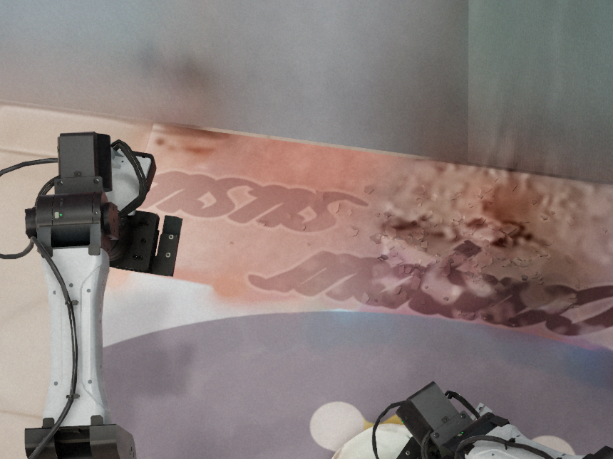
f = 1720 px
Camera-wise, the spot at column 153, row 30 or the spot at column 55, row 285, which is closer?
The spot at column 55, row 285.
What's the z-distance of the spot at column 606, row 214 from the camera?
2.34 m.
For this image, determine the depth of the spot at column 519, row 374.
2.21 m.
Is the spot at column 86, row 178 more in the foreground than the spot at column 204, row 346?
Yes.
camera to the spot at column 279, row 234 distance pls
2.36 m.
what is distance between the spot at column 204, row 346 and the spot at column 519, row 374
0.41 m.
